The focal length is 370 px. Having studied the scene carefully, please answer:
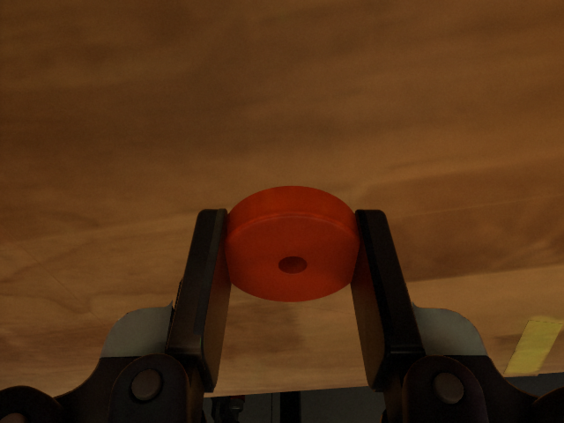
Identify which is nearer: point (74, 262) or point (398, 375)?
point (398, 375)

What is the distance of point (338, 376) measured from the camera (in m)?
0.304

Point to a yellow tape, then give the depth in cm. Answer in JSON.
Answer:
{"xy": [527, 361], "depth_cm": 28.0}

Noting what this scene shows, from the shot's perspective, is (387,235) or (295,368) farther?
(295,368)

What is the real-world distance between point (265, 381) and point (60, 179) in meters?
0.233

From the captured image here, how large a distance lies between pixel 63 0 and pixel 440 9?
117mm

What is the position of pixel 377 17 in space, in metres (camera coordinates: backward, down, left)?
(-0.116, -0.062, -0.030)

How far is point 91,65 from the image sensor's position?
128 millimetres

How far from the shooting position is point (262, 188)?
0.542 feet

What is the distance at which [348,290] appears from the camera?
21.9cm

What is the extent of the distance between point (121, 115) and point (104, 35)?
0.029 meters

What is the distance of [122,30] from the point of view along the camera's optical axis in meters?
0.120

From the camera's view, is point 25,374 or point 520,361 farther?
point 25,374

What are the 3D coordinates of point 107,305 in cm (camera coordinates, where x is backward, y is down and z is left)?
(-23.4, 6.0, 11.1)

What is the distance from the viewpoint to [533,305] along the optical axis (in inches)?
8.96

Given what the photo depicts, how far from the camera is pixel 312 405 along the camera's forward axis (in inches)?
69.51

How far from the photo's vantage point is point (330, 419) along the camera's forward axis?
1.708 m

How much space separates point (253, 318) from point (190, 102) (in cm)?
15.4
